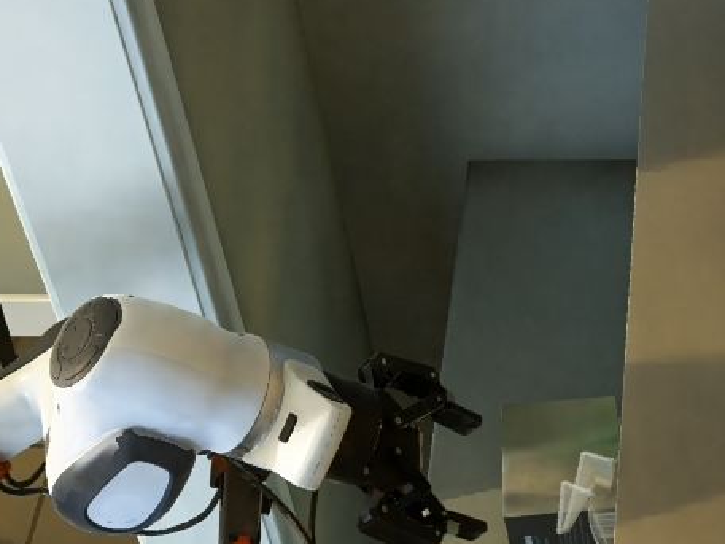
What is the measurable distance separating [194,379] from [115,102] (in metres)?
0.238

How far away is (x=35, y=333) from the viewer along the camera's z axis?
3.370 metres

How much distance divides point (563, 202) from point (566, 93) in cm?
11.5

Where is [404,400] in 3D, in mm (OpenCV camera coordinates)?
(50, 152, 2702)

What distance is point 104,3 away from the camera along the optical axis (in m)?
1.600

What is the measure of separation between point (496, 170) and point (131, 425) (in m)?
0.858

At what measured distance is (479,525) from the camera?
1.690m

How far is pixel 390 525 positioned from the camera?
1639 millimetres

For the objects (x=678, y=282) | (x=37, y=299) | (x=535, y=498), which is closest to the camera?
(x=678, y=282)

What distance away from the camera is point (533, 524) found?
1.941 meters

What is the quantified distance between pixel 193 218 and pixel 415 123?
0.588 m

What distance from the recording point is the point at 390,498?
1648 mm

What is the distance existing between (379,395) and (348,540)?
2.686 ft

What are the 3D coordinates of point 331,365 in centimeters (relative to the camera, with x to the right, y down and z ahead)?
(-3.2, 9.8, 238.8)

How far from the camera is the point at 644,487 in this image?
161.4cm

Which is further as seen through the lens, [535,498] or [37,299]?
[37,299]

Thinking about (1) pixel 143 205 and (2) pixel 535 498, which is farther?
(2) pixel 535 498

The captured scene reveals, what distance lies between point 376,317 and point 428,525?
0.941 m

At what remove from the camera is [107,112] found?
168.4cm

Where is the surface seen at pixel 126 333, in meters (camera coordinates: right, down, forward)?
(-0.160, 0.041, 1.544)

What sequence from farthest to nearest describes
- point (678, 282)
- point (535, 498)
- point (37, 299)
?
1. point (37, 299)
2. point (535, 498)
3. point (678, 282)

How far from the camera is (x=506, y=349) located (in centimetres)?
219.7
